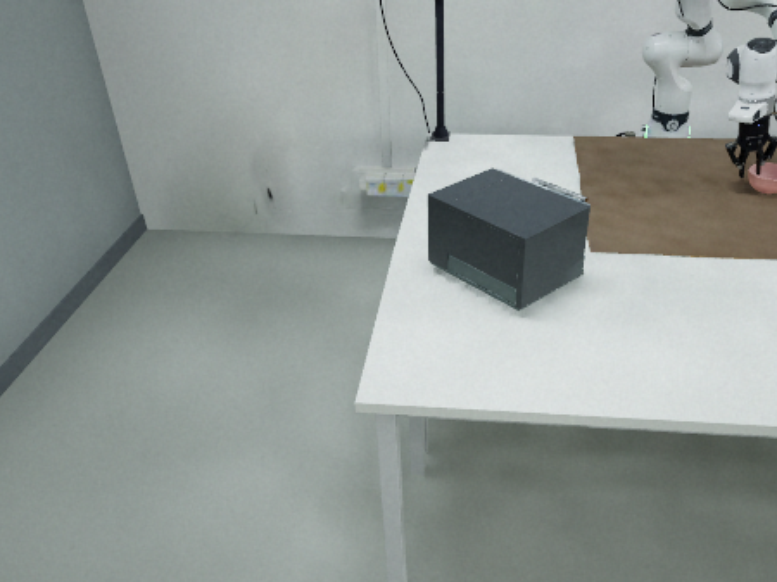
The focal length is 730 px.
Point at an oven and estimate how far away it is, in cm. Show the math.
Pixel: (541, 225)
Edge pixels: (428, 220), (585, 258)
Size in pixels = √((585 − 428)² + (258 − 220)²) = 162 px
Actual size ≈ 36.4 cm
Distance from the camera = focal length × actual size / size in pixels = 730 × 36.4 / 162 = 164.0 cm
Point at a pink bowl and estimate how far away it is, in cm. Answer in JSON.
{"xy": [765, 182], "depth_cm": 199.2}
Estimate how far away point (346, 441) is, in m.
2.356
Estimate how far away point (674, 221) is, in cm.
191.8
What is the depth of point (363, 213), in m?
3.389
